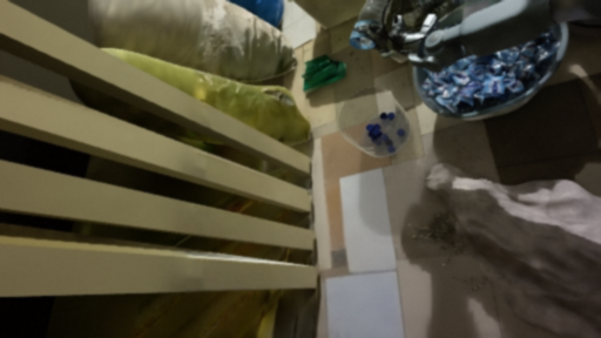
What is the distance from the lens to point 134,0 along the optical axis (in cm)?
117.9

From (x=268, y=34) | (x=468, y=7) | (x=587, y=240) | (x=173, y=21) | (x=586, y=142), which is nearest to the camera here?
(x=587, y=240)

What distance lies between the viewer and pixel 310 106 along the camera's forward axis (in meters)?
1.64

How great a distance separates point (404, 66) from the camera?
137.2cm

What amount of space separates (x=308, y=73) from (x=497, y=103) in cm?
89.6

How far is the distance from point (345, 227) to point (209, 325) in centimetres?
92.0

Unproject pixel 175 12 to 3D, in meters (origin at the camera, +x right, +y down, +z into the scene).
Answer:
(-0.497, -0.623, 1.274)

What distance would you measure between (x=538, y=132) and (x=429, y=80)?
378mm

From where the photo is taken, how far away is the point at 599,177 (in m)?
0.90

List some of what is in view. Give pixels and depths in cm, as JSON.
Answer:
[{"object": "round basin", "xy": [419, 73], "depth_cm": 117.1}, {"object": "crumpled label", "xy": [497, 81], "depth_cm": 94.5}, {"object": "crumpled labels", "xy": [519, 89], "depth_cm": 92.5}, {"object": "clear plastic container", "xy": [350, 123], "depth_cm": 133.7}, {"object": "green slatted rack", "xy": [324, 69], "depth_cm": 155.4}]

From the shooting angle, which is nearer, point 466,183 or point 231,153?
point 466,183

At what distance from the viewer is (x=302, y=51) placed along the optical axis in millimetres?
1788

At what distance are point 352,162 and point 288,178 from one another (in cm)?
35.9

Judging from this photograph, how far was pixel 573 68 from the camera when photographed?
3.302 ft

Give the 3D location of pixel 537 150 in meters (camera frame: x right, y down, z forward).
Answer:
(0.742, -0.057, 1.006)

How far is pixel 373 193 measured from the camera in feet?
4.26

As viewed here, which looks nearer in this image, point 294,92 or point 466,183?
point 466,183

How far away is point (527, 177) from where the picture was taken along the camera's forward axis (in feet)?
3.29
